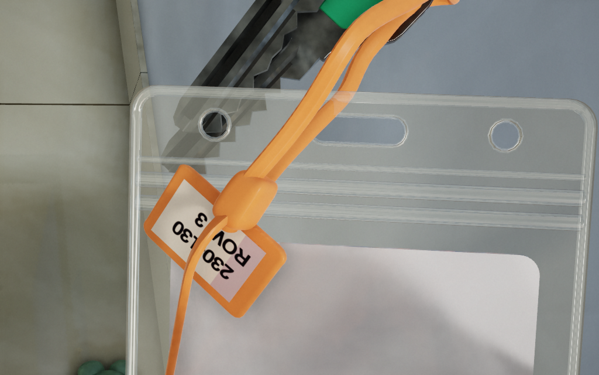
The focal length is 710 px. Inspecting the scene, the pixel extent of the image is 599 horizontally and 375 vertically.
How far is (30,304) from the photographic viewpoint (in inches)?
37.80

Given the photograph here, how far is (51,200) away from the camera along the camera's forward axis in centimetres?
102.3

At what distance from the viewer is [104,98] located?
3.656ft

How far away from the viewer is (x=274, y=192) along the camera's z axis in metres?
0.093

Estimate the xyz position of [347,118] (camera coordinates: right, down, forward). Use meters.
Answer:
(0.033, -0.047, 0.492)

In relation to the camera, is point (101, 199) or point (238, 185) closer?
point (238, 185)

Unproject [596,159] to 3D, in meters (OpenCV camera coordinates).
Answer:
(0.124, -0.012, 0.296)

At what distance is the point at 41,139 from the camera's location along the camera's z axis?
41.41 inches

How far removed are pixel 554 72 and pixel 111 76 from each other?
0.925 m

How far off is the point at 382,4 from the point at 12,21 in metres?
1.139

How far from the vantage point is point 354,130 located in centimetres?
48.4

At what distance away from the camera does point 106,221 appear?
3.419 ft

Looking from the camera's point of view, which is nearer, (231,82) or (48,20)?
(231,82)

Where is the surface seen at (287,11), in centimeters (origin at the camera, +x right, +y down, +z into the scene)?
(-0.2, -2.6, 10.6)

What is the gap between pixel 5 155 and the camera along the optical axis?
102.3 cm

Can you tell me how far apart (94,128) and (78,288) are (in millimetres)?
250

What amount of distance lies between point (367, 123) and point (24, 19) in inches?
32.77

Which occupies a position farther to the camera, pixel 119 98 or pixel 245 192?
pixel 119 98

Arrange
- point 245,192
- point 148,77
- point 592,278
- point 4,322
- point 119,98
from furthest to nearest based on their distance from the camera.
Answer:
point 119,98 → point 148,77 → point 4,322 → point 592,278 → point 245,192

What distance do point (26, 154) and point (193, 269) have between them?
40.15 inches

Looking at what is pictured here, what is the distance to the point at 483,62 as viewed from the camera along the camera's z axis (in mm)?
358

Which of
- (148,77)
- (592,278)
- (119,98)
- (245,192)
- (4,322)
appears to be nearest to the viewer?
(245,192)

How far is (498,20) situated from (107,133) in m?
0.843
